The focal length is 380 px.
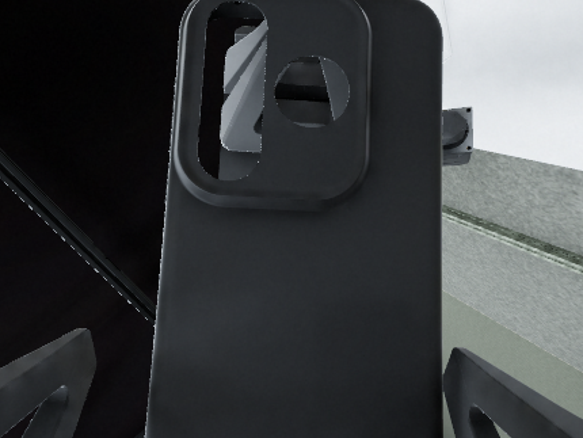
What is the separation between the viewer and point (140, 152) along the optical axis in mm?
1127

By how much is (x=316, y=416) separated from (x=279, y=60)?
95 millimetres

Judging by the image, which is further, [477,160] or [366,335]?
[477,160]

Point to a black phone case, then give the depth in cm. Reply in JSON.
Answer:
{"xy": [263, 373], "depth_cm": 9.7}

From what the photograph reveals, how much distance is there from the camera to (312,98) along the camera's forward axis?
0.191m

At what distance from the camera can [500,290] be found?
1693 mm

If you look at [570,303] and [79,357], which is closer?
[79,357]

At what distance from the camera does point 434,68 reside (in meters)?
0.112

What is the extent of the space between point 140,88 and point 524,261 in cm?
143.8

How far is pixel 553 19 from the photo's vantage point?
280 mm

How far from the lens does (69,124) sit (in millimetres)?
1015

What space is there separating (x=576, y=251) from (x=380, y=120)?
141.7cm

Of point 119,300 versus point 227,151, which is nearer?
point 227,151

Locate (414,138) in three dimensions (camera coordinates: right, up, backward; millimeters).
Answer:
(34, 22, -109)

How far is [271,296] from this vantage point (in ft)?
0.328

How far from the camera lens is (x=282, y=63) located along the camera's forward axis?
4.26 inches

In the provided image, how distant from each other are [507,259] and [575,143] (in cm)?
136.5

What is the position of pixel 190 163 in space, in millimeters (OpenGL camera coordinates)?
(-27, 15, -102)
